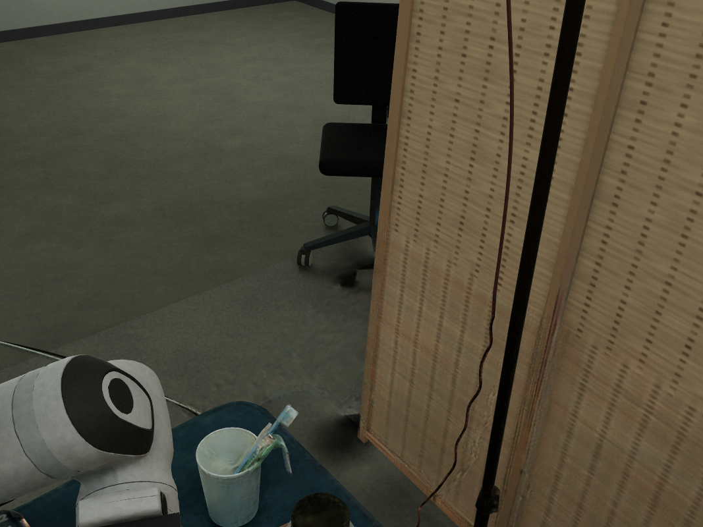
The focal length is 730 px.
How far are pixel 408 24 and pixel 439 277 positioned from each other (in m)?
0.54

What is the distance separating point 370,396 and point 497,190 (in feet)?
2.72

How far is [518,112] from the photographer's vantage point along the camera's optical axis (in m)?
1.28

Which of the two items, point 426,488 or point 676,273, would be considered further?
point 426,488

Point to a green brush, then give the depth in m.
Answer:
[250,464], 0.858 m

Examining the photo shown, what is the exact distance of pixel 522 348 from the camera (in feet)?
4.80

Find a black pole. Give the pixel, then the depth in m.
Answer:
(550, 138), 0.743 m

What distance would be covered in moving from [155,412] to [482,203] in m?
0.89

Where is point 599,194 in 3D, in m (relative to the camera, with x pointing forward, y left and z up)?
(1.207, -0.414, 0.116)

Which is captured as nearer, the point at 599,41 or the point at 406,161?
the point at 599,41

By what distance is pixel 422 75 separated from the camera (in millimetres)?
1418

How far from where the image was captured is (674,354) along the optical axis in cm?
118.0

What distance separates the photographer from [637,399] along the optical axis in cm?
126.7

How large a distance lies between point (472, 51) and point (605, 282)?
1.562 feet

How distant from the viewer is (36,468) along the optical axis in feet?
1.91

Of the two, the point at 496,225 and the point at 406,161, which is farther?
the point at 406,161

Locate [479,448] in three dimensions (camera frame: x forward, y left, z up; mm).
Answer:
(1672, -295, -427)

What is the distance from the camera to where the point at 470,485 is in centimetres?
174.6

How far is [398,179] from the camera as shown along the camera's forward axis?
5.188 feet
